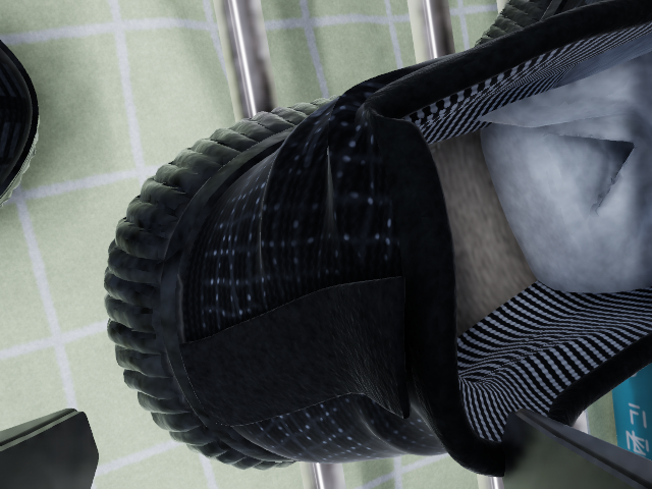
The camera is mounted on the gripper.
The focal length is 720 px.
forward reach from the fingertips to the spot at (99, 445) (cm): 8
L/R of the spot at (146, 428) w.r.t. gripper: left
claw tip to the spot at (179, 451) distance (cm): 16
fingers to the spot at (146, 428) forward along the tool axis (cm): 9
